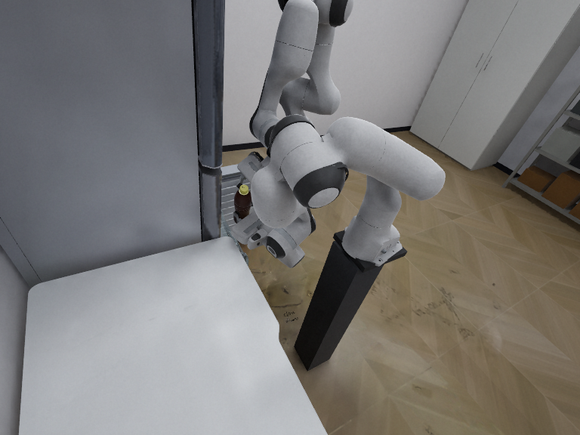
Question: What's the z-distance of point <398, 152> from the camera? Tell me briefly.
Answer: The photo places point <398, 152> at a depth of 0.68 metres.

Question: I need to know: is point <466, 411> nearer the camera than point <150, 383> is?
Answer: no

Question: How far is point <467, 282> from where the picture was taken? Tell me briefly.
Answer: The depth of point <467, 282> is 2.16 metres.

